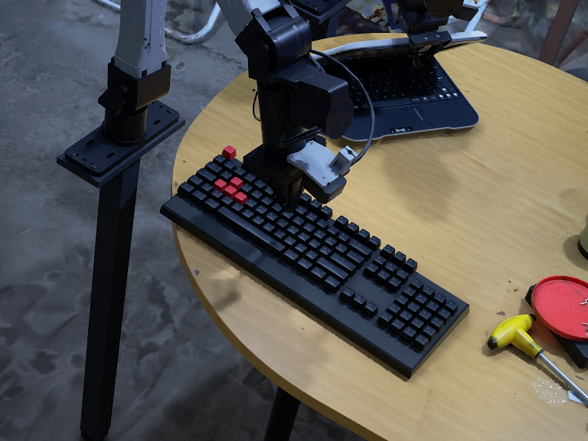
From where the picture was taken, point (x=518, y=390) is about 1.52 metres away.
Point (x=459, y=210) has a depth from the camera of 1.77 metres.
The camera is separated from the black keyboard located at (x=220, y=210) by 1.63 metres.
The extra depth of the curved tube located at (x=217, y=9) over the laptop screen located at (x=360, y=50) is 1.46 metres.
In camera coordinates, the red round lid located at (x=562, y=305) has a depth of 1.62 metres.
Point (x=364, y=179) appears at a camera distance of 1.79 metres.
